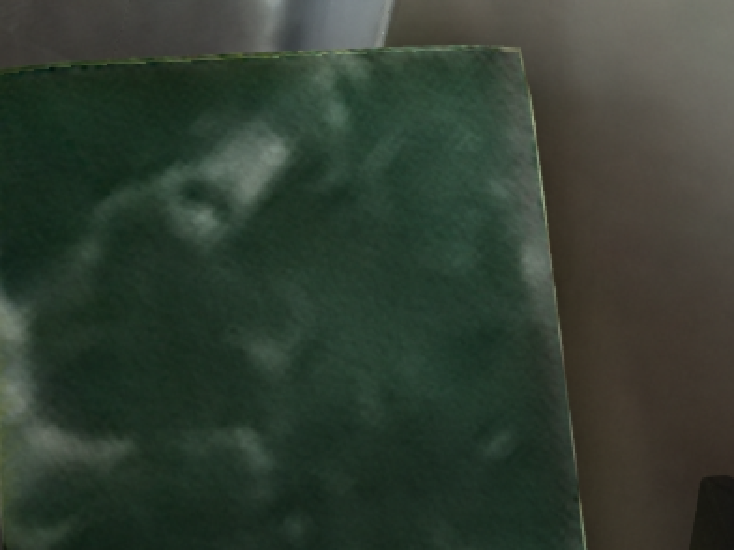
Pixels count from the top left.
Q1. For alignment with pixel <538, 378>, would you move the gripper left or right?
A1. Right.

Q2. The distance from the gripper fingertips to pixel <339, 173> is what, in centimeters?
A2. About 4.9 cm.

Q3. Where does pixel <538, 378> lie vertically with respect to the gripper's line of approach, according to the wrist camera, in centimeters?
A3. Up: 1.6 cm.

Q4. Compute the distance along the gripper's forward axis from the finger tips to pixel <538, 378>. I need it in centimeters.
A4. About 1.3 cm.

